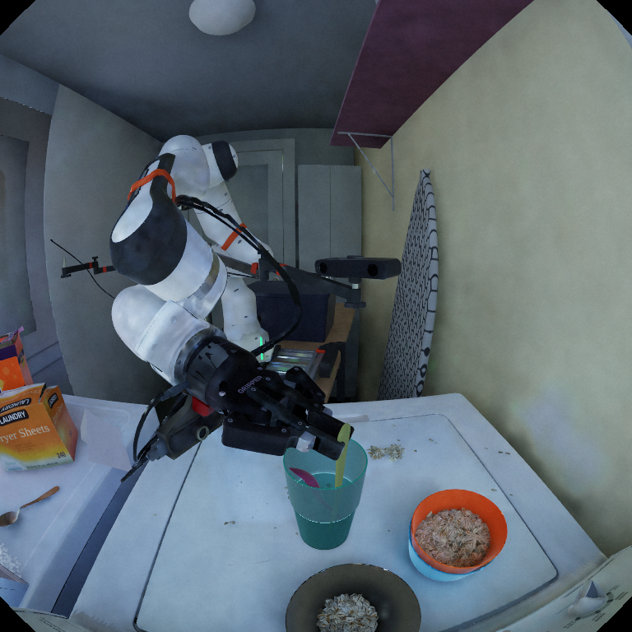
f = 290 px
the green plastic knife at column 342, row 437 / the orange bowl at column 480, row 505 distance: 22.8 cm.
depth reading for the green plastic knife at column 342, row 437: 24.3 cm.
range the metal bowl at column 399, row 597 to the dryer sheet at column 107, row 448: 50.6 cm.
